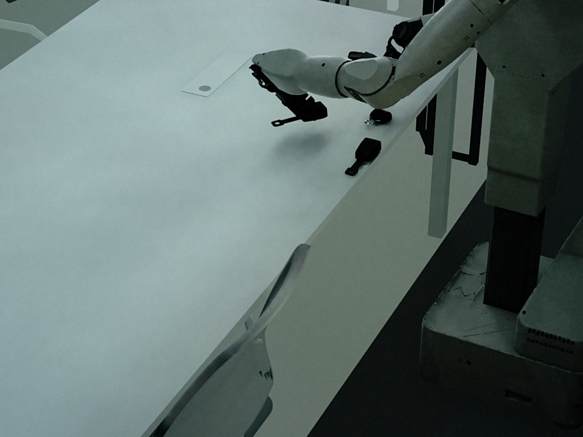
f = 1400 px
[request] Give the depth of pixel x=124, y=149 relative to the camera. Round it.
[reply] The camera is 13 ft from pixel x=124, y=149.
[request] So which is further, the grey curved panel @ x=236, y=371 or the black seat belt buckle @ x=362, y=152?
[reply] The black seat belt buckle, by depth.
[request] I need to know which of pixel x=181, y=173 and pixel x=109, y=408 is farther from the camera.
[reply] Pixel x=181, y=173 is farther.
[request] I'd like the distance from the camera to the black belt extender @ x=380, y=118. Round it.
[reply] Around 13 ft.
